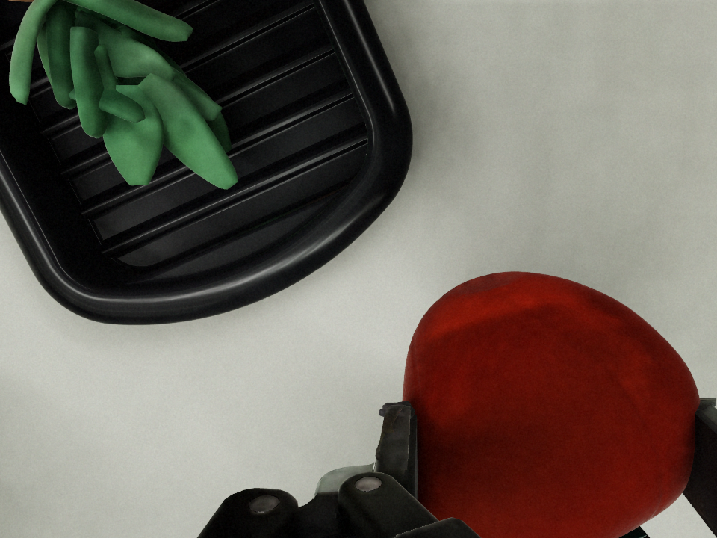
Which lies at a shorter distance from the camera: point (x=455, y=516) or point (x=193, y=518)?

point (x=455, y=516)

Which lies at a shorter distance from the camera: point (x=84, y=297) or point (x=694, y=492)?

point (x=694, y=492)

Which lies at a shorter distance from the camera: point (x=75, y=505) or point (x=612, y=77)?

point (x=612, y=77)

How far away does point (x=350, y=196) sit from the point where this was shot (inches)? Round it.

9

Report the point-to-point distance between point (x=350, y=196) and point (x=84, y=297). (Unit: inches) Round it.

4

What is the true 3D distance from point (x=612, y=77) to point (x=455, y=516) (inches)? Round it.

7

